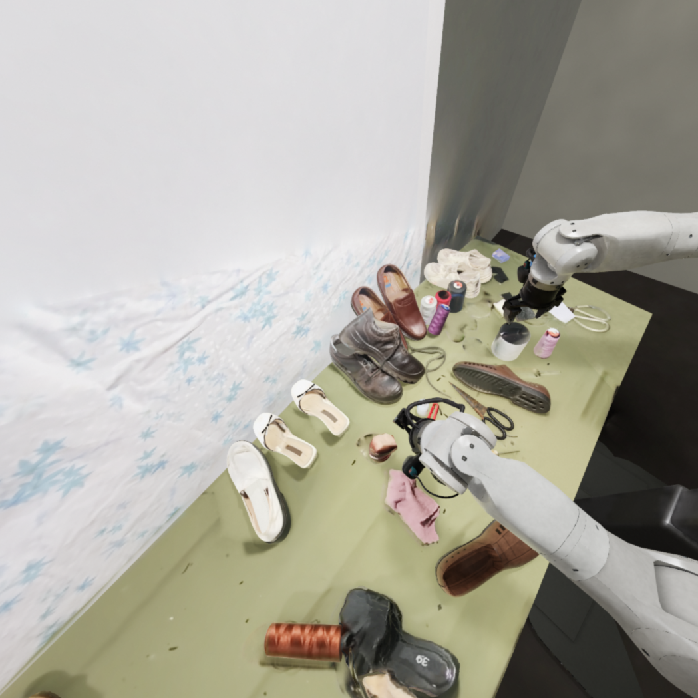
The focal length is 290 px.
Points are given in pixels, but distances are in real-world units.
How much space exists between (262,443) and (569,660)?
123.2 cm

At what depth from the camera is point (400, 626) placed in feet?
2.12

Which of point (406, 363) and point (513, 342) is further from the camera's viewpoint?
point (513, 342)

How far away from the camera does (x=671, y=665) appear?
33.4cm

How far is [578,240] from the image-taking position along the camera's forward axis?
1.758 ft

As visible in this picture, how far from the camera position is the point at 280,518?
2.391 ft

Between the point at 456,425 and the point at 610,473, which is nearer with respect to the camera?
the point at 456,425

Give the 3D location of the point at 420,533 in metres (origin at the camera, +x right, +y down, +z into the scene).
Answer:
(0.169, 0.441, 0.713)

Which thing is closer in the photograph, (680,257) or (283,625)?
(680,257)

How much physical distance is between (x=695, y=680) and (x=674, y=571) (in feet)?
0.31

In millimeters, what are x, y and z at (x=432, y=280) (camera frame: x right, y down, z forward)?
(327, -273, 1108)

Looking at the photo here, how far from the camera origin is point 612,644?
3.271 ft

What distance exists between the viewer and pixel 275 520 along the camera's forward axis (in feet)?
2.33

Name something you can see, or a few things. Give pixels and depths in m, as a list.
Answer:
- white loafer (274,524): 0.703 m
- black slide sandal (433,676): 0.582 m
- copper thread spool (297,647): 0.622 m
- brown shoe (495,549): 0.625 m

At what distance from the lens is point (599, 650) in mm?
995

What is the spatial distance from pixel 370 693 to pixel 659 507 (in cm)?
77.9

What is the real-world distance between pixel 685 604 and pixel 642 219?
0.57m

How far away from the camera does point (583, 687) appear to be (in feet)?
3.16
